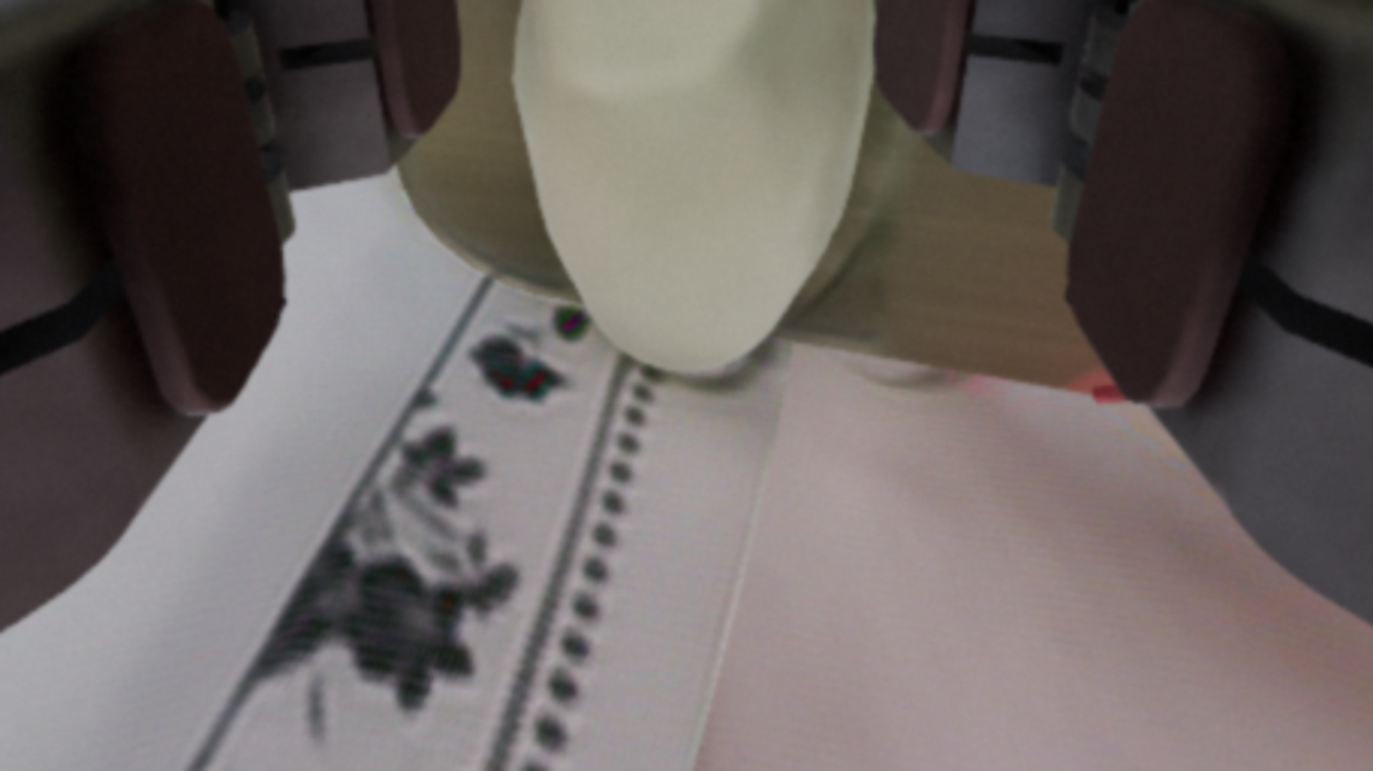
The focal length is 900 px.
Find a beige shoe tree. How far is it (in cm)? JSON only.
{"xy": [739, 152], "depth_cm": 16.0}
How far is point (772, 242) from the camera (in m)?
0.187
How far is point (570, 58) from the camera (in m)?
0.150
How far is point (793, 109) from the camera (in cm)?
16.0
